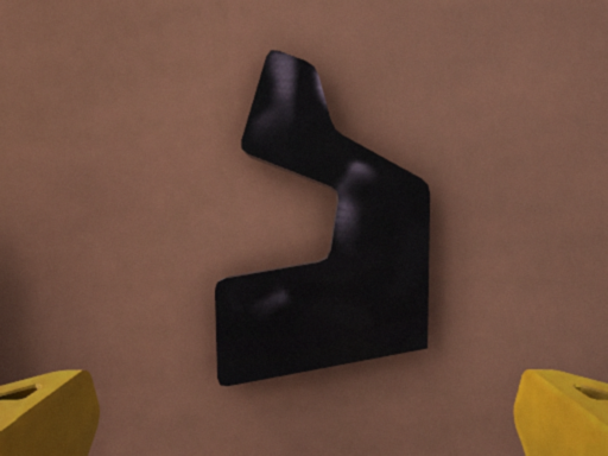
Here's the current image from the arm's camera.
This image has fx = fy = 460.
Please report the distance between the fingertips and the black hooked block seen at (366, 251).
About 5.2 centimetres from the black hooked block seen at (366, 251).
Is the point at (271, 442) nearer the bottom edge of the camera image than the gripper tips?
Yes.
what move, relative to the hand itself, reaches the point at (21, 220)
Should be 8.8 centimetres to the left, 0.9 centimetres up and 6.1 centimetres forward.
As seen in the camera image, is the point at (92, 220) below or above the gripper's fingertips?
The point at (92, 220) appears above the gripper's fingertips in the camera image.
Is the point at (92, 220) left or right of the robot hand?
Left!
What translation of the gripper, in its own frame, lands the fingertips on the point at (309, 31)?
0.2 centimetres to the right, 6.2 centimetres up and 8.8 centimetres forward, relative to the hand.
